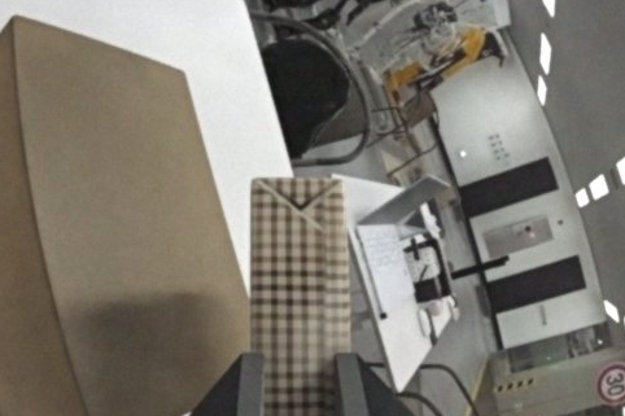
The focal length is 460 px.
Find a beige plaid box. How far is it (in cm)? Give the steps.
Location: (319, 302)
Edges: (248, 338), (349, 338)
Size in pixels = 349 − 248 = 101 px
Physical size ≈ 3.0 cm
Depth = focal length × physical size / size in pixels = 460 × 3.0 / 101 = 13.7 cm
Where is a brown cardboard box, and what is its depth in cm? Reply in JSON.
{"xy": [141, 338], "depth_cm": 20.8}
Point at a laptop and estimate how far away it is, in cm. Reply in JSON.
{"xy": [381, 245], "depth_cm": 127.9}
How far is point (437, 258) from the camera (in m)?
1.480
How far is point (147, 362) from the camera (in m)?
0.206
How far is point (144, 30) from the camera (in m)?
0.465
